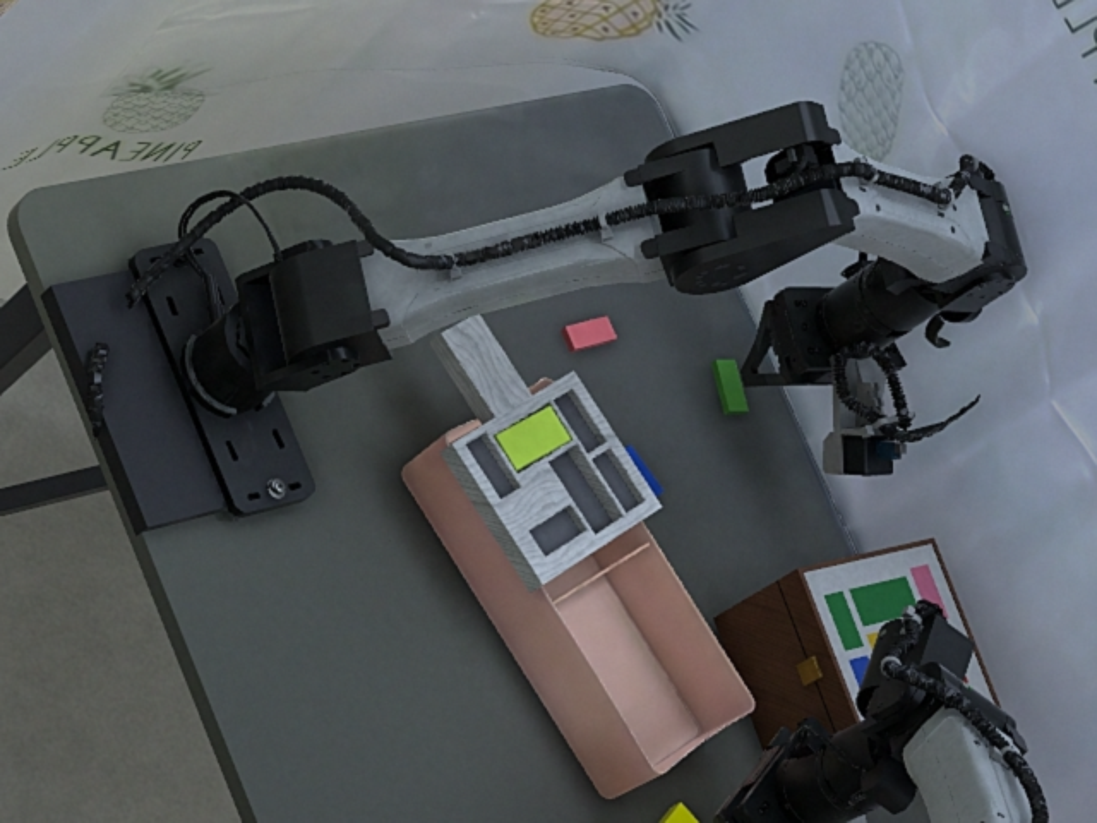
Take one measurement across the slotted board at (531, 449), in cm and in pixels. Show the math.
Real span ≈ 18.5 cm
Edges: (452, 327), (596, 550)
Span in pixels = sqrt((596 - 452)^2 + (550 - 327)^2) = 265 px
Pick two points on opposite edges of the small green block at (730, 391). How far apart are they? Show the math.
Real span ≈ 4.4 cm
Edges: (723, 360), (736, 414)
Span in pixels = sqrt((736 - 723)^2 + (414 - 360)^2) = 56 px
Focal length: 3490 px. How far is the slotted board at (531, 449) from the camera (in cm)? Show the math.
Distance = focal length * real span / span in pixels = 3490 * 18.5 / 265 = 243.6 cm
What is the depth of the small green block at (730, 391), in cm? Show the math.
Distance = focal length * real span / span in pixels = 3490 * 4.4 / 56 = 274.2 cm
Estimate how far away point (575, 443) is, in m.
2.464
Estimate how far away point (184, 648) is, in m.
2.326
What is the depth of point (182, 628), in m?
2.327
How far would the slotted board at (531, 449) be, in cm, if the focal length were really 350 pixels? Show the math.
Distance = focal length * real span / span in pixels = 350 * 18.5 / 265 = 24.4 cm
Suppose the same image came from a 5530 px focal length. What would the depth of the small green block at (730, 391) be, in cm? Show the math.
Distance = focal length * real span / span in pixels = 5530 * 4.4 / 56 = 434.5 cm
